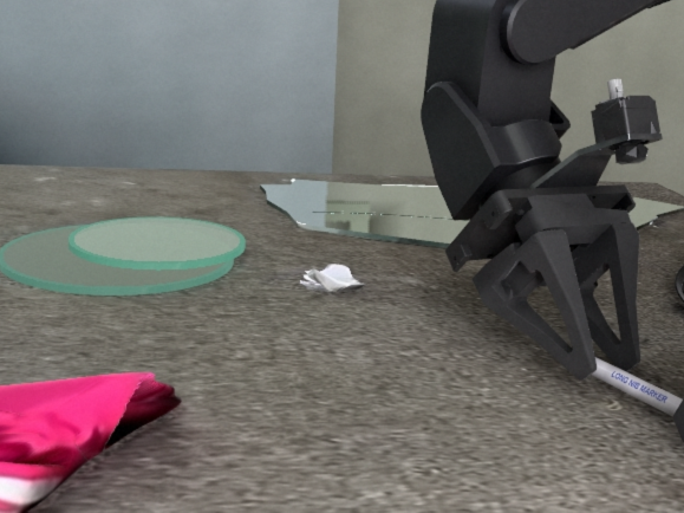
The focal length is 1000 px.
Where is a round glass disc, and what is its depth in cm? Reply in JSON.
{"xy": [190, 246], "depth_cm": 74.1}
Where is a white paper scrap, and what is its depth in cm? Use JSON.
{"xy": [333, 280], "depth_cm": 69.3}
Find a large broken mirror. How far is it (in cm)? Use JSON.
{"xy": [336, 214], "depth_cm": 89.2}
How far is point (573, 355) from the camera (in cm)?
54.5
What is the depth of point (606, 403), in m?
0.540
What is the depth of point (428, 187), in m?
1.032
